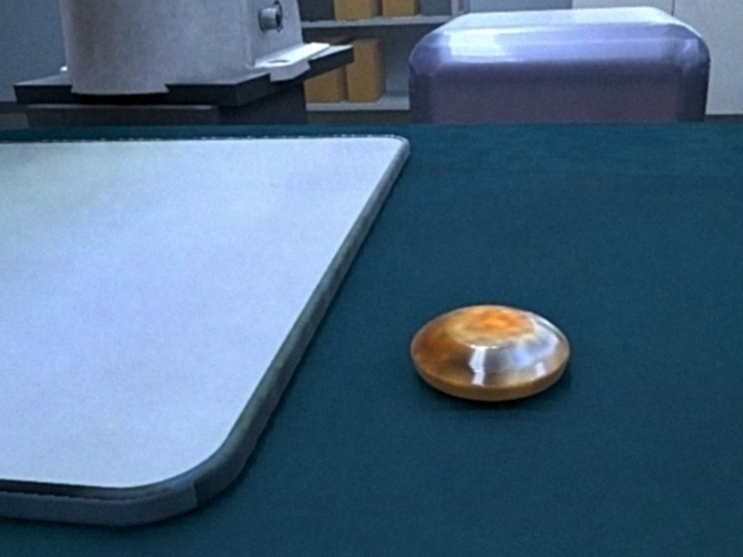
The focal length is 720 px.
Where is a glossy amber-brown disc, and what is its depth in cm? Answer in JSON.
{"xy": [512, 358], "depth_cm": 12.7}
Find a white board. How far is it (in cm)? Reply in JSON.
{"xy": [135, 355], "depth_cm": 14.0}
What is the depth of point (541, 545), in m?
0.097
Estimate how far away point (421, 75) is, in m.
0.509
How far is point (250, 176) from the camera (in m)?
0.260
